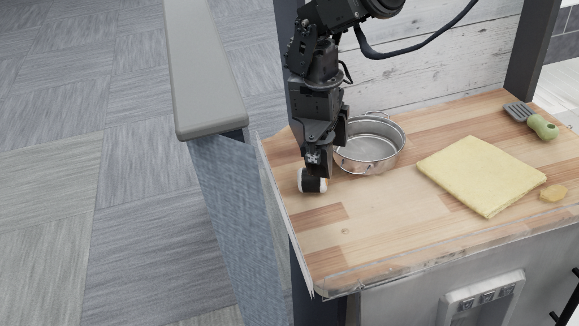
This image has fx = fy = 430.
**Question:** How far from the camera would you say the yellow cloth near (472,167) is (cm)? Number only.
**Answer:** 52.8

**Question:** Checking: how far is the metal pot near (372,157) from my camera right now (cm)? Number only.
**Answer:** 57.3

**Question:** Would you say the spot at (462,195) or the spot at (34,215) is farther from the camera?
**Answer:** spot at (34,215)

